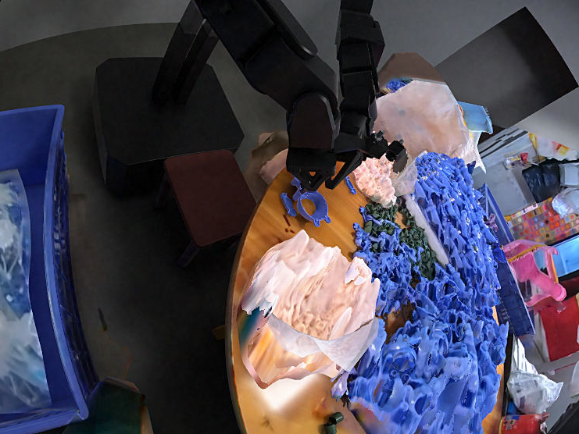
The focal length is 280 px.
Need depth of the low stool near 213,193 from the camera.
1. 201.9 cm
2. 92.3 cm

2. 92.3 cm

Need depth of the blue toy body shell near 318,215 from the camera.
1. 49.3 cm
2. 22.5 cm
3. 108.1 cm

1. 49.3 cm

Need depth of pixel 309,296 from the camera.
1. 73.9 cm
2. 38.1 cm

2. 38.1 cm

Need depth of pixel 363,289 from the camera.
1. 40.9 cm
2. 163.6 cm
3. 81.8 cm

1. 40.9 cm

